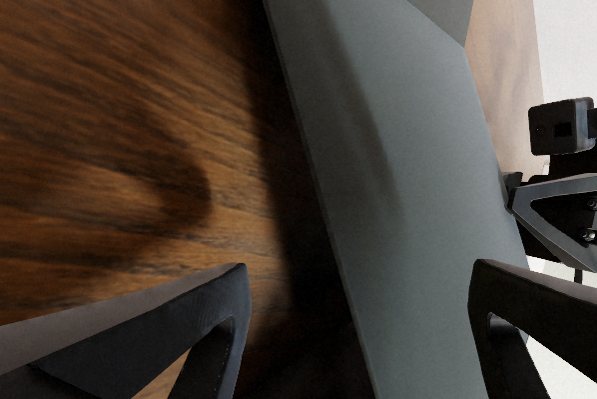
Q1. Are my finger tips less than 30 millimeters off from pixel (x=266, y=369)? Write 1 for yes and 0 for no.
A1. 0

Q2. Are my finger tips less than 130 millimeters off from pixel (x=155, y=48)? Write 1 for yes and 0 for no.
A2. 1

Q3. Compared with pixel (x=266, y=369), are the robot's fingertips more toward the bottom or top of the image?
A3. top

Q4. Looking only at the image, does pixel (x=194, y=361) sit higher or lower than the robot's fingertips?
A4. lower

